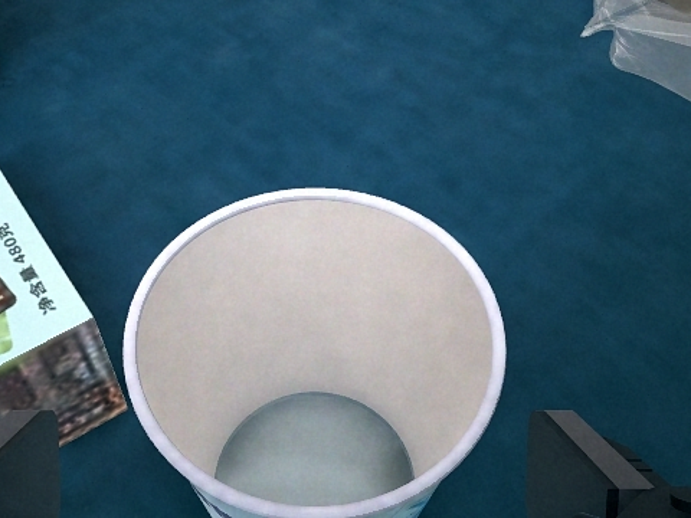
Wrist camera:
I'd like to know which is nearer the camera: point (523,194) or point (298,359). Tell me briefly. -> In the comparison between point (523,194) and point (298,359), the closer to the camera is point (298,359).
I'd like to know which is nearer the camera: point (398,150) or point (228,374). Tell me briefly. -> In the comparison between point (398,150) and point (228,374), the closer to the camera is point (228,374).
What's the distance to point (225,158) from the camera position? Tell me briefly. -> The distance from the camera to point (225,158) is 292 mm.
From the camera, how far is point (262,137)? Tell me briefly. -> Along the camera's viewing axis, point (262,137) is 299 mm out.
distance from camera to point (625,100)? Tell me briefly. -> The distance between the lens and point (625,100) is 318 mm.
